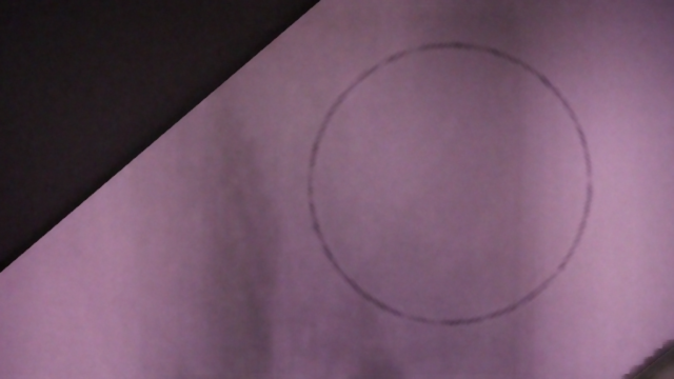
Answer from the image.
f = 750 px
> Work out how far the spot at (609, 23) is from the spot at (107, 211). (Unit: mm) Digits only.
118
> Tell me the distance from the viewpoint to the spot at (354, 161). (Unit: mm) Digits only.
167
> distance from camera to the spot at (601, 295), in mm? Digits only.
168
> If I drew a straight line from the spot at (354, 161) to the spot at (110, 316), how long would it be, in mm? Digits only.
66
> Tell me how far it is between the spot at (510, 34) and the spot at (601, 295). (Unit: mm) Digits only.
62
> How far away from the viewer does the spot at (440, 146) sit, in mm? Digits only.
166
> Give the depth of the spot at (107, 211) relative to the camera. (Unit: mm) Digits only.
169
